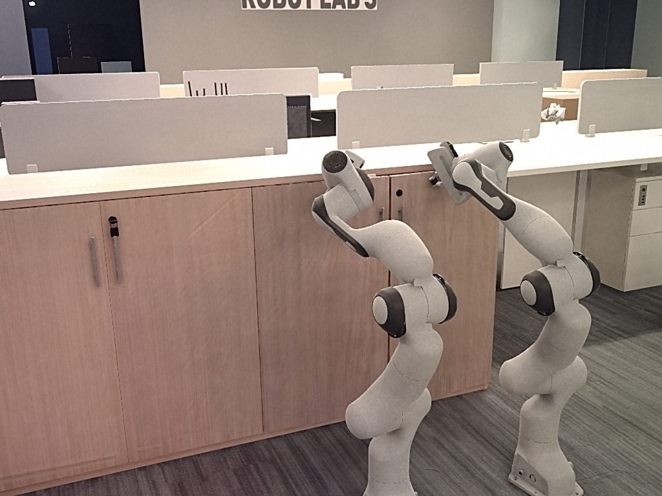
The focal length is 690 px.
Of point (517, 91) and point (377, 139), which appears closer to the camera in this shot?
point (377, 139)

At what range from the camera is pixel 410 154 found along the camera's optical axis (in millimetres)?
2462

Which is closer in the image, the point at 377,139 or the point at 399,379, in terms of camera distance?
the point at 399,379

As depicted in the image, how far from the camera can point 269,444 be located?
2.297 metres

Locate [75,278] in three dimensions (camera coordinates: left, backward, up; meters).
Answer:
(0.715, -1.936, -0.084)

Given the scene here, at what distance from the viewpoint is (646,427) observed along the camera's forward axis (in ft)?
7.738

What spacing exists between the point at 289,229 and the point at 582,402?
127.9cm

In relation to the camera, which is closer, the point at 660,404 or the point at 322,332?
the point at 322,332

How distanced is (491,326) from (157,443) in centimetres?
123.7

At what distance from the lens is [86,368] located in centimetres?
201.5

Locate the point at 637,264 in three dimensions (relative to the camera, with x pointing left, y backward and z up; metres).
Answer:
(-1.570, -3.550, -0.085)

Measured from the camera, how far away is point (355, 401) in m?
1.788

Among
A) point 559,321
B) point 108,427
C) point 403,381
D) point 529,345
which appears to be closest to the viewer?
point 403,381

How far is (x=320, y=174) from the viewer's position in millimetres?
2134

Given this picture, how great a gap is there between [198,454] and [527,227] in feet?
4.136

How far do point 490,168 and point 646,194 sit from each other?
1.761m

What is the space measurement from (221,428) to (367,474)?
1.611 ft

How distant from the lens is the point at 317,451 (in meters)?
2.253

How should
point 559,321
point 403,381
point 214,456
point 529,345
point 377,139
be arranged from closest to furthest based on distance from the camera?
1. point 403,381
2. point 559,321
3. point 214,456
4. point 529,345
5. point 377,139

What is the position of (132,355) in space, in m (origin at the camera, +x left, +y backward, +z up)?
(0.591, -2.057, -0.320)

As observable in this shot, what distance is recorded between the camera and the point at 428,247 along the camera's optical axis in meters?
2.333

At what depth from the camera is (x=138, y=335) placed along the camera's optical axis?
6.721 feet

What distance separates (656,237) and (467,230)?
167.4 centimetres
